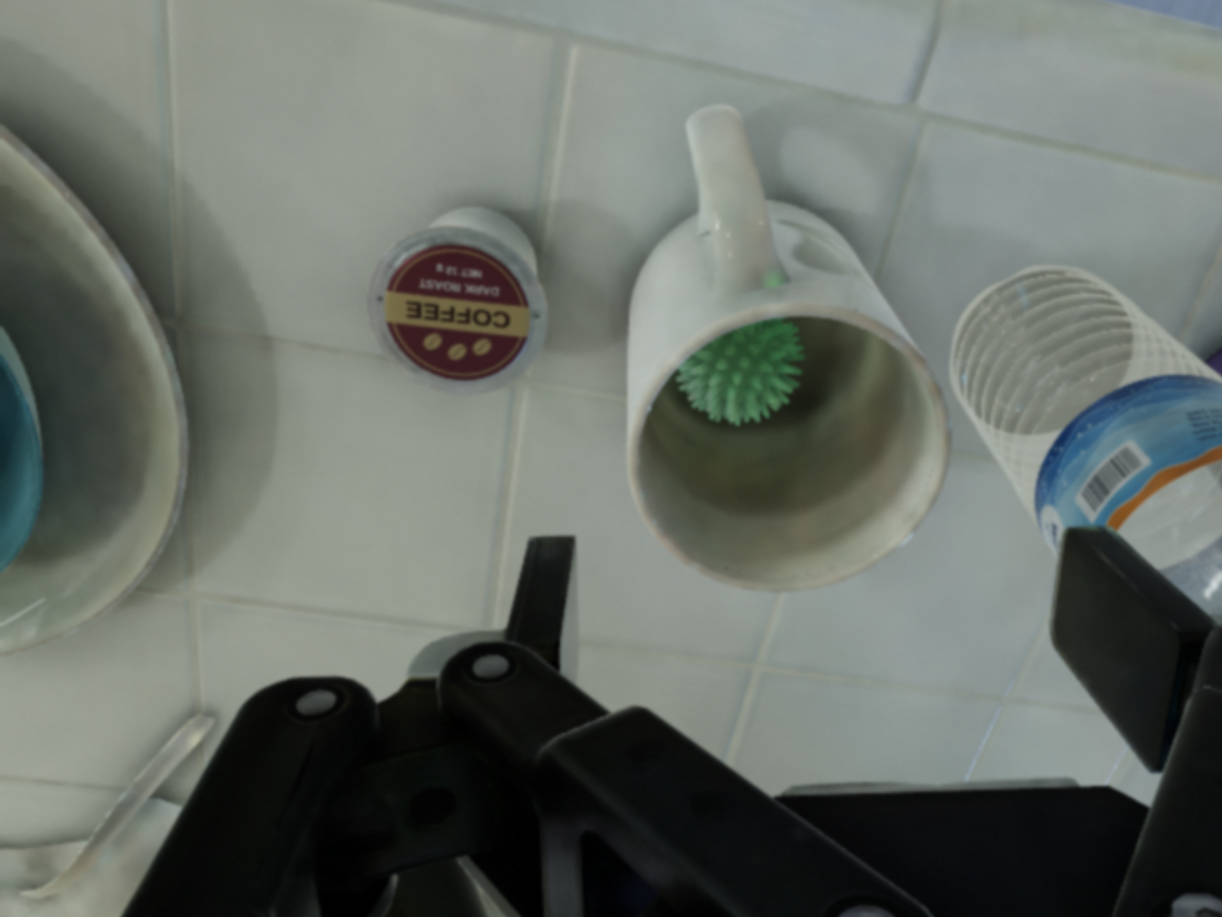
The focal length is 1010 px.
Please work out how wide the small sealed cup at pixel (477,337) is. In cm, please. 5.1 cm
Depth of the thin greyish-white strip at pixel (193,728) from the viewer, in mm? 413 mm
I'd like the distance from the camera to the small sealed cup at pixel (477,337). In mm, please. 292 mm
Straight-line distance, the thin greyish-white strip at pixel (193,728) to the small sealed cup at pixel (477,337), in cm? 23.5 cm
